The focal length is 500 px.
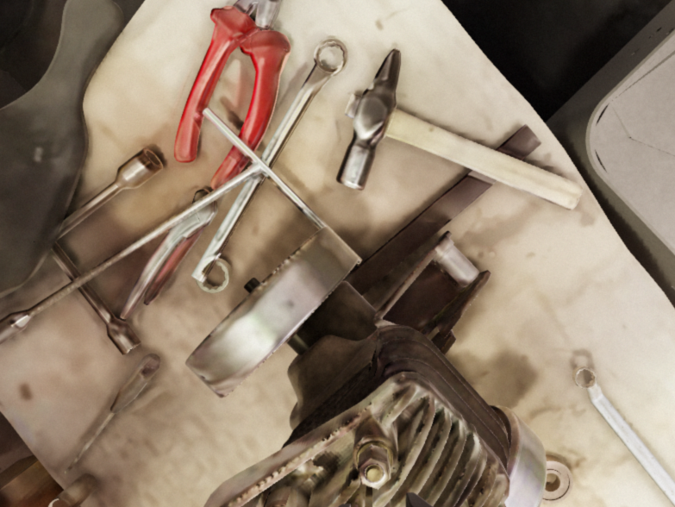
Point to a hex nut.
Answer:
(373,456)

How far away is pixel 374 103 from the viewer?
0.360 meters

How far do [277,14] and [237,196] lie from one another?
142mm

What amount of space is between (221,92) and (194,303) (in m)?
0.168

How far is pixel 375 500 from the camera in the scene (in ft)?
0.608

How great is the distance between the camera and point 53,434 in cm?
44.1

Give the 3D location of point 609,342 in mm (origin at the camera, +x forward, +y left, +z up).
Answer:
(386, -215, -70)

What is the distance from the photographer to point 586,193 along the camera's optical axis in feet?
1.245

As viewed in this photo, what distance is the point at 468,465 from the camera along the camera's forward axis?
19.3 cm

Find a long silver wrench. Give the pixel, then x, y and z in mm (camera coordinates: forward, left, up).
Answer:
(666, 484), at (377, -253, -177)

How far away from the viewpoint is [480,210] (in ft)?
1.263

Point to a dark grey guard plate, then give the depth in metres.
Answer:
(21, 179), 0.381 metres

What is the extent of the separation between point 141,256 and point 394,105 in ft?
0.764

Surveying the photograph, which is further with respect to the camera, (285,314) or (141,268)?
(141,268)

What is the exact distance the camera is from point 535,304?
389 mm

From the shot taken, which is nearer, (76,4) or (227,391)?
(227,391)

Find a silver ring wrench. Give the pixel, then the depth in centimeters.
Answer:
(285, 127), 37.7 centimeters

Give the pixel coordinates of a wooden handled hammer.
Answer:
(354, 172)

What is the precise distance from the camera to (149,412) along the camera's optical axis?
43.1 cm

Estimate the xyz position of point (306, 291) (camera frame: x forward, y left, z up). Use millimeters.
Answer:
(286, 17, -21)

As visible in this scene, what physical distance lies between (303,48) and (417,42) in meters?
0.089

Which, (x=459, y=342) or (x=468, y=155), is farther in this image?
(x=459, y=342)
